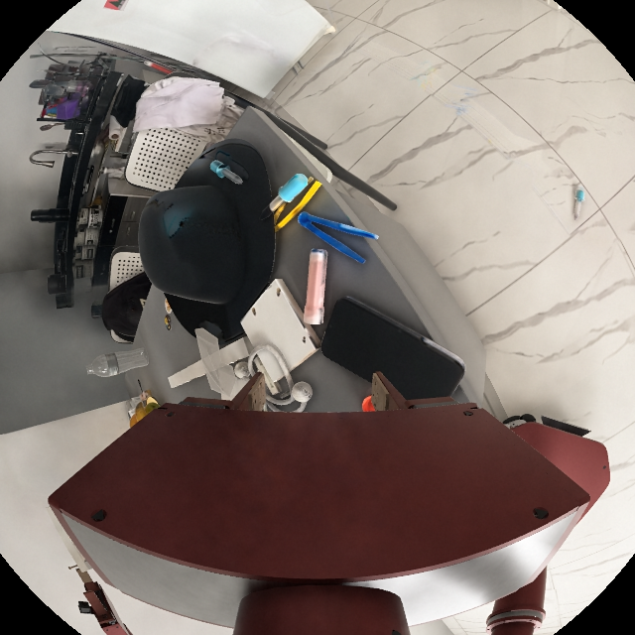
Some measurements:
depth at the clear water bottle seen at (119,361): 67.4 cm
the white panel seen at (262,322) range from camera: 38.8 cm
farther from camera (point (220,599) vs the grey looped cord seen at (301,390)): the grey looped cord seen at (301,390)
point (502,491) camera distance: 4.8 cm
range to point (363,456): 7.4 cm
depth separation point (282,352) to point (173,363): 26.6 cm
